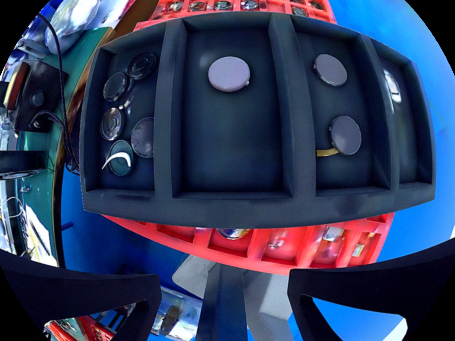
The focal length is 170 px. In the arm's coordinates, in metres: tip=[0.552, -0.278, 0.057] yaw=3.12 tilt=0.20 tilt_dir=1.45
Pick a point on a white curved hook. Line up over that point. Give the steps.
White curved hook: at (122, 157)
Going straight down, the gripper lands at: (227, 223)
Gap right in the picture ≈ -0.130 m
Gap up in the picture ≈ 0.060 m
Picture right, in the arm's axes = (cos(yaw), sin(yaw)) = (cos(3.12), sin(3.12)) = (-1.000, 0.022)
Picture up, in the arm's axes = (-sin(yaw), cos(yaw)) = (-0.022, -1.000)
Move = gap right · picture right + gap up · picture up = -0.130 · (-1.000, 0.022) + 0.060 · (-0.022, -1.000) = (0.129, -0.063) m
Goal = tip + move = (0.552, -0.278) + (0.129, -0.063) = (0.681, -0.341) m
Distance to move = √(0.129² + (-0.063)²) = 0.144 m
Already lined up (within 0.02 m)? 0.144 ≥ 0.02, so no
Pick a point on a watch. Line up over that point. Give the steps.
Watch: at (235, 76)
Going straight down, the gripper lands at: (227, 223)
Gap right in the picture ≈ 0.008 m
Gap up in the picture ≈ 0.145 m
Picture right, in the arm's axes = (cos(yaw), sin(yaw)) = (cos(3.12), sin(3.12)) = (-1.000, 0.022)
Picture up, in the arm's axes = (-sin(yaw), cos(yaw)) = (-0.022, -1.000)
Move = gap right · picture right + gap up · picture up = 0.008 · (-1.000, 0.022) + 0.145 · (-0.022, -1.000) = (-0.011, -0.145) m
Goal = tip + move = (0.552, -0.278) + (-0.011, -0.145) = (0.541, -0.423) m
Distance to move = √((-0.011)² + (-0.145)²) = 0.145 m
Already lined up (within 0.02 m)? 0.145 ≥ 0.02, so no
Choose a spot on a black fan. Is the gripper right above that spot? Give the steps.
Black fan: at (37, 153)
Going straight down, the gripper lands at: (227, 223)
Gap right in the picture ≈ -0.366 m
Gap up in the picture ≈ 0.077 m
Picture right, in the arm's axes = (cos(yaw), sin(yaw)) = (cos(3.12), sin(3.12)) = (-1.000, 0.022)
Picture up, in the arm's axes = (-sin(yaw), cos(yaw)) = (-0.022, -1.000)
Move = gap right · picture right + gap up · picture up = -0.366 · (-1.000, 0.022) + 0.077 · (-0.022, -1.000) = (0.364, -0.085) m
Goal = tip + move = (0.552, -0.278) + (0.364, -0.085) = (0.916, -0.363) m
Distance to move = √(0.364² + (-0.085)²) = 0.374 m
Lined up (within 0.02 m)? 0.374 ≥ 0.02, so no
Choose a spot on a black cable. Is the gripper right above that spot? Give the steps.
Black cable: at (67, 162)
Going straight down, the gripper lands at: (227, 223)
Gap right in the picture ≈ -0.308 m
Gap up in the picture ≈ 0.056 m
Picture right, in the arm's axes = (cos(yaw), sin(yaw)) = (cos(3.12), sin(3.12)) = (-1.000, 0.022)
Picture up, in the arm's axes = (-sin(yaw), cos(yaw)) = (-0.022, -1.000)
Move = gap right · picture right + gap up · picture up = -0.308 · (-1.000, 0.022) + 0.056 · (-0.022, -1.000) = (0.307, -0.063) m
Goal = tip + move = (0.552, -0.278) + (0.307, -0.063) = (0.859, -0.341) m
Distance to move = √(0.307² + (-0.063)²) = 0.313 m
Lined up (within 0.02 m)? 0.313 ≥ 0.02, so no
